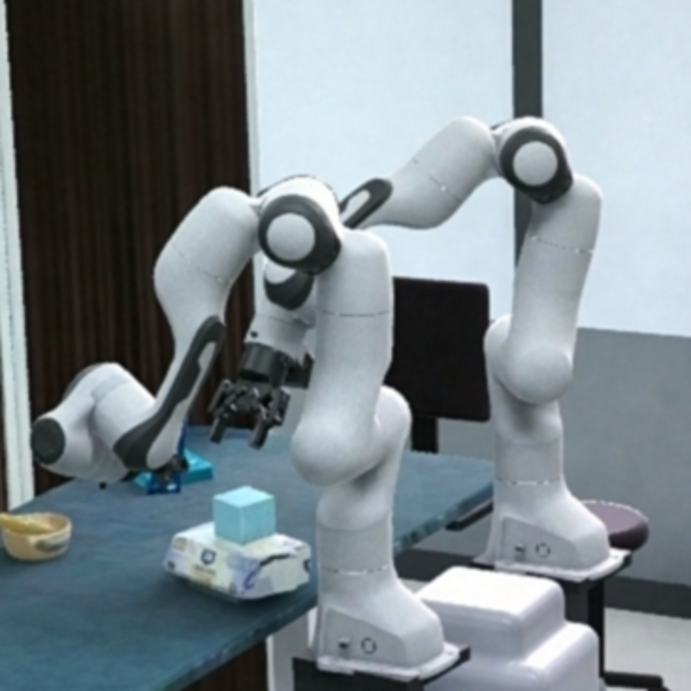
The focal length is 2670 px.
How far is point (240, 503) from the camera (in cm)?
424.1
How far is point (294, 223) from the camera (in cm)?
368.5
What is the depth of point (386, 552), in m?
3.898
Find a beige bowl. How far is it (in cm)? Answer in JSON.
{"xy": [16, 541], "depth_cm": 446.5}
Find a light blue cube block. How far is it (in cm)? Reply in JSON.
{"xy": [243, 524], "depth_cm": 423.6}
